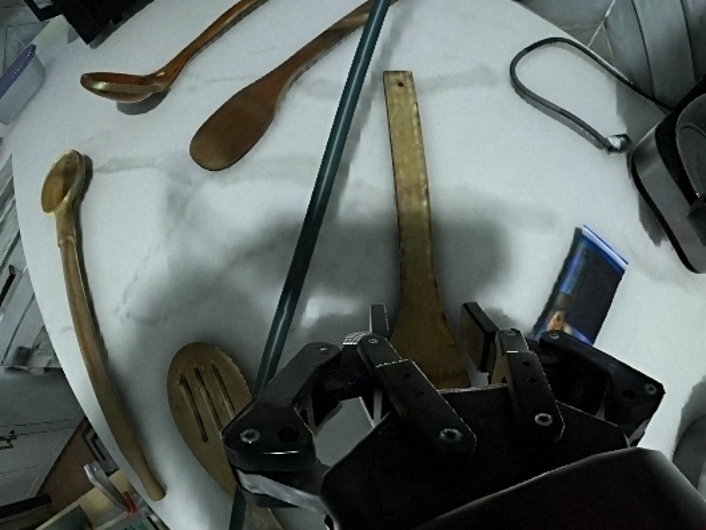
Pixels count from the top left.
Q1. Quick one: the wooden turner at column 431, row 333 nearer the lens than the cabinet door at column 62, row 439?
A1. yes

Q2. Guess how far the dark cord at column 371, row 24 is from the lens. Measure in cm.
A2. roughly 12 cm

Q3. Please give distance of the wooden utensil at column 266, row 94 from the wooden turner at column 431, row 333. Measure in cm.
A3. roughly 22 cm

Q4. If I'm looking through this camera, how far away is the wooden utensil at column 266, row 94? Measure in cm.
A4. roughly 23 cm

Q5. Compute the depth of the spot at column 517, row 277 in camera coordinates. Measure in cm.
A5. roughly 19 cm

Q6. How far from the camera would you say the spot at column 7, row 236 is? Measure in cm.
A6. roughly 36 cm

